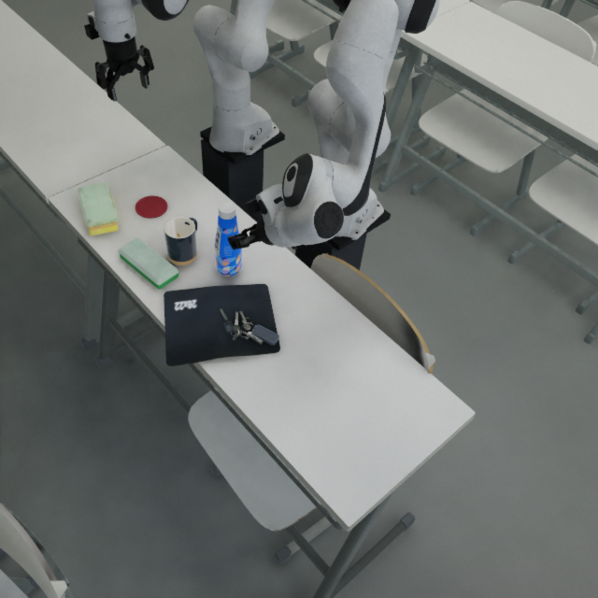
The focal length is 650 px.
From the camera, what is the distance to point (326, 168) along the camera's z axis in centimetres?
127.6

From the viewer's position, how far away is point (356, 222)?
5.824 ft

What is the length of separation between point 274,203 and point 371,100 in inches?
11.06

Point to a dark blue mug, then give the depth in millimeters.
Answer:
(181, 252), 1643 millimeters

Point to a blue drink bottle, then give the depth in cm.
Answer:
[227, 265], 163.1 cm

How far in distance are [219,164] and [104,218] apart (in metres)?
0.451

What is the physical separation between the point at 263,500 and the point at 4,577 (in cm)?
63.0

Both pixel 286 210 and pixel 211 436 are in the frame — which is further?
pixel 211 436

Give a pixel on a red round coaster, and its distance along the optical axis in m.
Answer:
(146,205), 1.818 m

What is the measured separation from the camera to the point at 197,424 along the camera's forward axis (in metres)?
1.796

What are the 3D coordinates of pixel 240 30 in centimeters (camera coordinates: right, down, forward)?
(-15.1, -69.7, 168.2)

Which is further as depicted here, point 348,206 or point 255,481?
point 255,481

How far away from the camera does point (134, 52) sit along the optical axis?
154.9 cm

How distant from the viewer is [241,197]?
2.116 meters

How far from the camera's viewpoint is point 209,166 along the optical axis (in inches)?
81.50

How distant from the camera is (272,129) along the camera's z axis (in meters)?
2.046

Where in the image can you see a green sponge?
(152,263)

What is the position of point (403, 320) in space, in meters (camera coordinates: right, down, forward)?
(0.251, 0.051, 1.560)

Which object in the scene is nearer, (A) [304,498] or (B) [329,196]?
(B) [329,196]

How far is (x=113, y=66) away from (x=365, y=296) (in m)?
0.834

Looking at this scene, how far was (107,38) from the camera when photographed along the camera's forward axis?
1.494 meters
